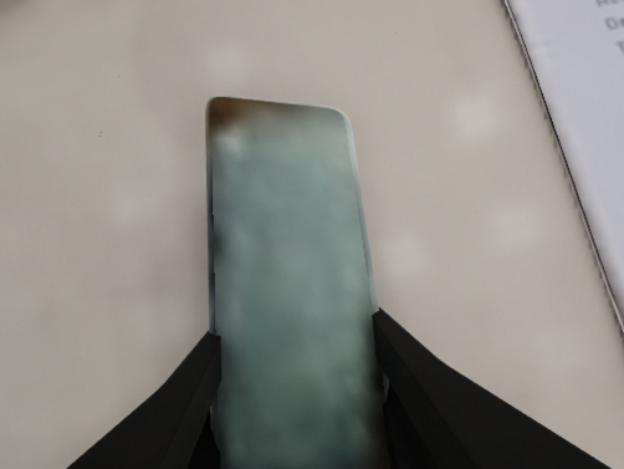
the spot at pixel (609,178) vs the green rectangular block at (296,169), which is further away
Answer in a sentence. Of the spot at pixel (609,178) and the green rectangular block at (296,169), the more remote from the camera is the spot at pixel (609,178).
I'd like the distance from the camera to the spot at pixel (540,437). (in mm) Answer in a sentence. The camera's distance to the spot at pixel (540,437) comes out to 57 millimetres.
Which is farther away in this picture, the spot at pixel (276,315) or the spot at pixel (410,398)? Answer in a sentence. Depth comparison of the spot at pixel (276,315) and the spot at pixel (410,398): the farther is the spot at pixel (276,315).
From the camera's point of view, is the spot at pixel (226,171) more than 55 millimetres away? yep
